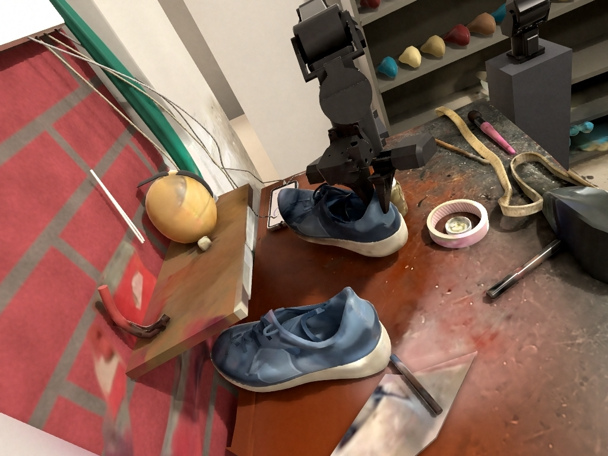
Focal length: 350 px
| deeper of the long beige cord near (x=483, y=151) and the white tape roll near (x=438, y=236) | The long beige cord |
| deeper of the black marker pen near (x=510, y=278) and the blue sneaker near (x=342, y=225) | The blue sneaker |
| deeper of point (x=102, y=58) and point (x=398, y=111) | Point (x=398, y=111) |
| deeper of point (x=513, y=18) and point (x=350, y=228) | Point (x=513, y=18) |
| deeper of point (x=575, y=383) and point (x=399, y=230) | Point (x=399, y=230) |
